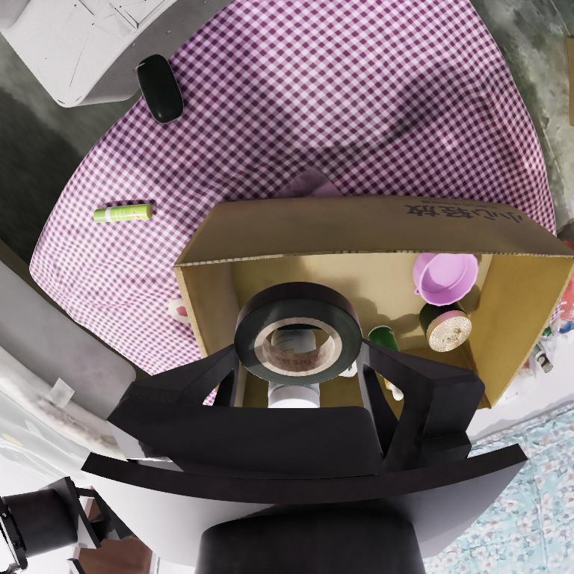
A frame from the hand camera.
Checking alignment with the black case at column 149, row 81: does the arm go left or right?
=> Left
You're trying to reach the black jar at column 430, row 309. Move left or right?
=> Right
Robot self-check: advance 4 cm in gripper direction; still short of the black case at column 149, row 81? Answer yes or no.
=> Yes
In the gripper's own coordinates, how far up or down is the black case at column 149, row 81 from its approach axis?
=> 17 cm up
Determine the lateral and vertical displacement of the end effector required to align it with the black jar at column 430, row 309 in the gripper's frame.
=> 15 cm right, 4 cm down
